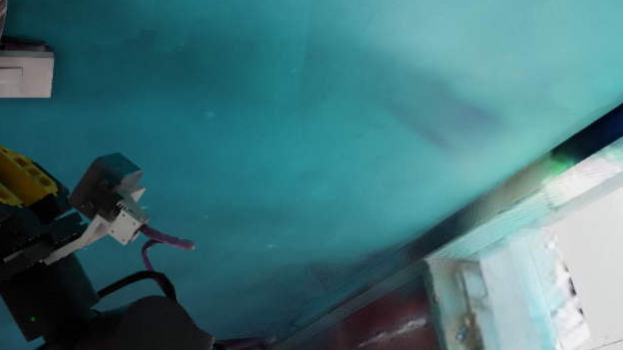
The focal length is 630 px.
Q: Where along the depth axis is point <505, 200>, counting from the camera? Round it.
A: 104 centimetres.
Q: Give the depth of point <274, 301> relative to the camera. Round it.
A: 150 centimetres.
Q: For my depth test, please say which of point <508, 214> and point <195, 291> is the farther object.
A: Point <195, 291>.
